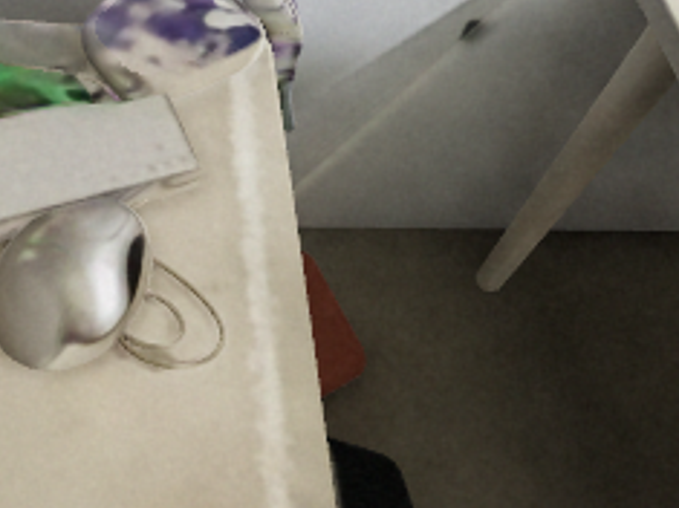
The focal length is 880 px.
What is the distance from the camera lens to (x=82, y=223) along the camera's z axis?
2.148 feet

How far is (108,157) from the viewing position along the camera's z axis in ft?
2.30

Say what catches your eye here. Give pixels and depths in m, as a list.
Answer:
- light grey box (145, 142): 0.715 m
- shiny silver dome (39, 316): 0.617 m

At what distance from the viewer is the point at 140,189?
0.70 meters

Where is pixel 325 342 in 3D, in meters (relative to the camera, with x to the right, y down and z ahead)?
(-0.027, 0.131, 1.366)

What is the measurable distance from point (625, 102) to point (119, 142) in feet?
2.22

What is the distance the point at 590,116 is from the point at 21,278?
81.1 cm

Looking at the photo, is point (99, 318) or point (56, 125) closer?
point (99, 318)

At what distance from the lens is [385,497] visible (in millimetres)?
1233

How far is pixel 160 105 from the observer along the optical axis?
738 millimetres

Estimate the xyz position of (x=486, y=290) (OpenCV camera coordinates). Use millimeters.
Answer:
(245, 57, 1547)

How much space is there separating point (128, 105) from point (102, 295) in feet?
0.60

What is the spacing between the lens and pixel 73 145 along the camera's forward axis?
0.70 m

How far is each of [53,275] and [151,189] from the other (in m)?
0.12

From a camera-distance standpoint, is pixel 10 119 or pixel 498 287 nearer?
pixel 10 119

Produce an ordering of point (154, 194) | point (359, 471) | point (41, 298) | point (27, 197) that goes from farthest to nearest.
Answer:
point (359, 471)
point (154, 194)
point (27, 197)
point (41, 298)

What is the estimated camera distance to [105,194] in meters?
0.69

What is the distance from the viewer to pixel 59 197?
0.67 metres
